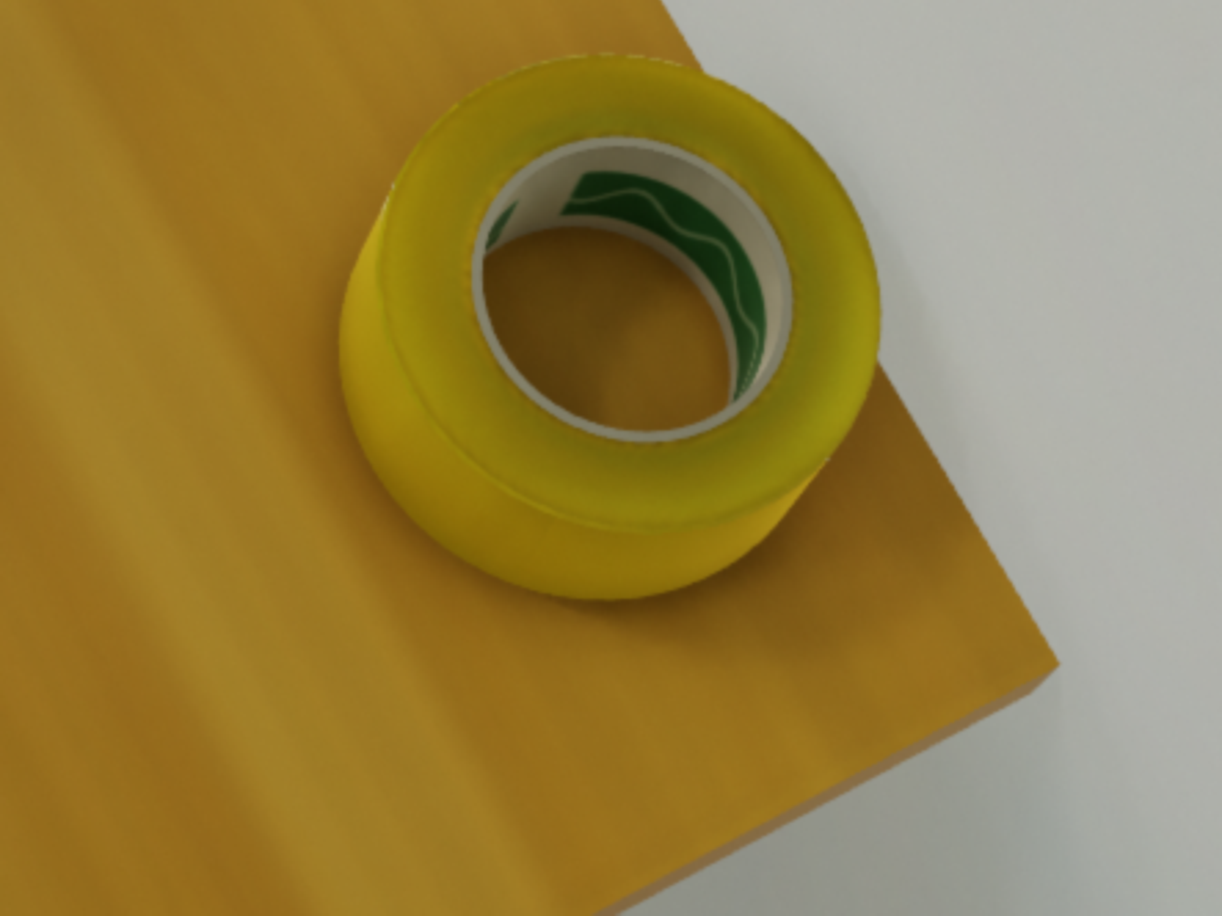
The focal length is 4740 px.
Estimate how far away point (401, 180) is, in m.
1.179
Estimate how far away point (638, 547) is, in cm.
117.1
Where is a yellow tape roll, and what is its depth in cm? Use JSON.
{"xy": [542, 164], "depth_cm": 119.3}
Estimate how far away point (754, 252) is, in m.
1.214
